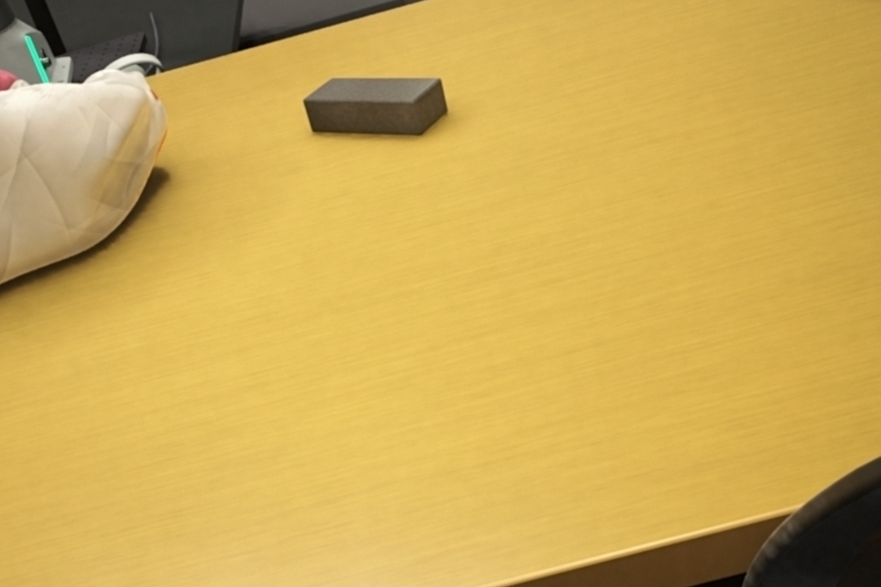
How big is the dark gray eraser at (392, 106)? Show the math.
Real size ≈ 12.9 cm
Edge pixels: (304, 106), (447, 106)
Apparent size = 447 - 304 = 143 px
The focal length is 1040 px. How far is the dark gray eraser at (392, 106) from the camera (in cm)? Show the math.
Depth = focal length · real size / apparent size = 1040 · 12.9 / 143 = 93.8 cm
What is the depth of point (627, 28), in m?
0.99
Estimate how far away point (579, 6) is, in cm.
106.8
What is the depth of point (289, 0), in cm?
255.1
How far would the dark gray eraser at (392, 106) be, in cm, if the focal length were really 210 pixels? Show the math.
Depth = focal length · real size / apparent size = 210 · 12.9 / 143 = 18.9 cm
